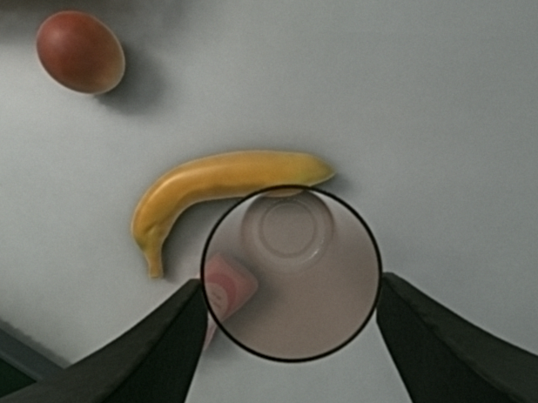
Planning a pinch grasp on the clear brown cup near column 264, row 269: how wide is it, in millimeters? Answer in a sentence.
To grasp the clear brown cup near column 264, row 269, the gripper must open about 72 millimeters.

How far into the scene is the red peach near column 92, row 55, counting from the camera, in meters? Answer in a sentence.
The z-distance from the camera to the red peach near column 92, row 55 is 0.233 meters.

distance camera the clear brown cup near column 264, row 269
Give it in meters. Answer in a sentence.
From the viewpoint of this photo, the clear brown cup near column 264, row 269 is 0.199 meters away.

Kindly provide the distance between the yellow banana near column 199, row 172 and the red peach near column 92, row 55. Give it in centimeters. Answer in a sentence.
The direct distance between the yellow banana near column 199, row 172 and the red peach near column 92, row 55 works out to 12.6 centimeters.

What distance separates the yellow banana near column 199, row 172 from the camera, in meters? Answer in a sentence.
The yellow banana near column 199, row 172 sits 0.238 meters from the camera.

